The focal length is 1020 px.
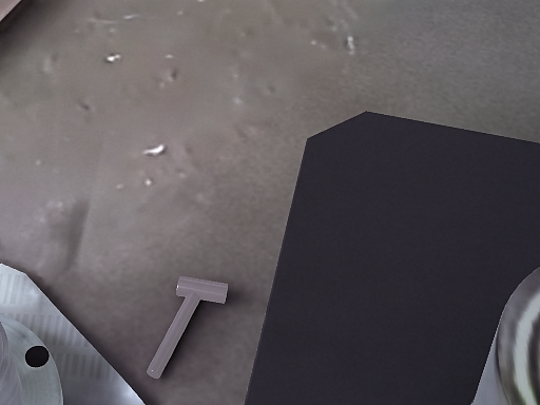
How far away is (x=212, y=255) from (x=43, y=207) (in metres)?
0.247

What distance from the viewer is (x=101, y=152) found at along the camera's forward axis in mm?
1482

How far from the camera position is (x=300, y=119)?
5.076 ft

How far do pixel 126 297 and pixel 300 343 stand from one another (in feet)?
1.239

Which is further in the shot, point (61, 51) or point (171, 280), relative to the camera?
point (61, 51)

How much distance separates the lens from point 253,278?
1.359 meters

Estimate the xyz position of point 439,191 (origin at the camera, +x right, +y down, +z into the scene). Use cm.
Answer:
(19.2, -1.3, 115.6)

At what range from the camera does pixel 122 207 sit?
142.1cm

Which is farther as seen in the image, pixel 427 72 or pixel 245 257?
pixel 427 72

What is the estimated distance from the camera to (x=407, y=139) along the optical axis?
1203 millimetres

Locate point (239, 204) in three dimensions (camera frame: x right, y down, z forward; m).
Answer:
(-0.042, 0.002, 1.438)

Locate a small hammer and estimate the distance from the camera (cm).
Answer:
(212,292), 131.4 cm

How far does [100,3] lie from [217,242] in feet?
1.718

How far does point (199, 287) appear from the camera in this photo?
1.315 metres

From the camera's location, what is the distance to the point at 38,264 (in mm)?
1353

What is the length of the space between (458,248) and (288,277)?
19.1 cm

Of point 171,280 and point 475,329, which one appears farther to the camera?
point 171,280

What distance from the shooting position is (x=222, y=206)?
56.43 inches
